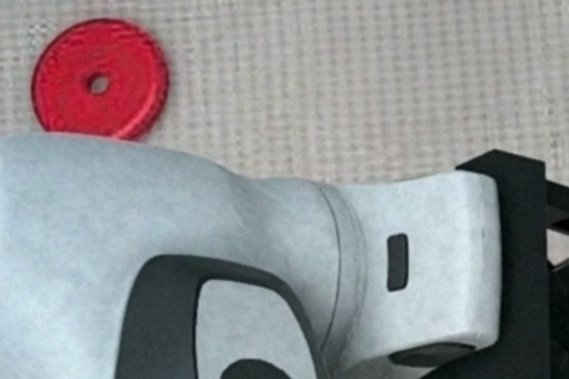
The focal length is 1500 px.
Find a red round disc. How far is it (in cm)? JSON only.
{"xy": [52, 74], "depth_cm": 105.1}
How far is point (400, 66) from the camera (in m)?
1.028
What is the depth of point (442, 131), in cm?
101.4
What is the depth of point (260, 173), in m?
1.024
